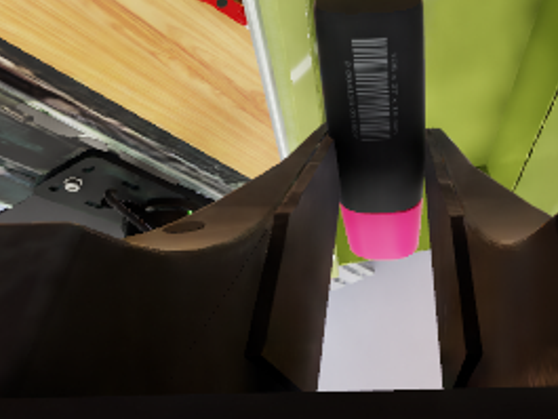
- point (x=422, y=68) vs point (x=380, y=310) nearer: Point (x=422, y=68)
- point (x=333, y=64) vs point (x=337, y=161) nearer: Point (x=333, y=64)
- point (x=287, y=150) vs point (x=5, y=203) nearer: Point (x=287, y=150)
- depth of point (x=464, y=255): 7.4cm
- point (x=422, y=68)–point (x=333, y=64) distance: 2.1cm
